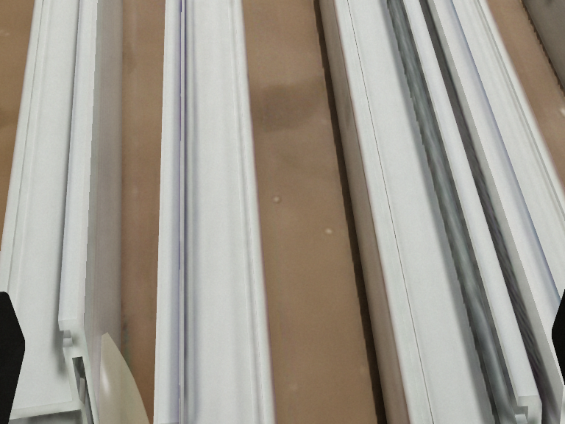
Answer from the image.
Seen from the camera, of the white profile located at (445, 271) and the point at (331, 17) the further one is the point at (331, 17).
The image puts the point at (165, 100) at a depth of 23.1 cm.
The range from the camera to the point at (513, 336) is 18.2 cm.
In terms of distance to the camera, between the point at (487, 18) and the point at (426, 408) the larger belongs to the point at (487, 18).
The point at (193, 101) sits 25.6 cm from the camera.
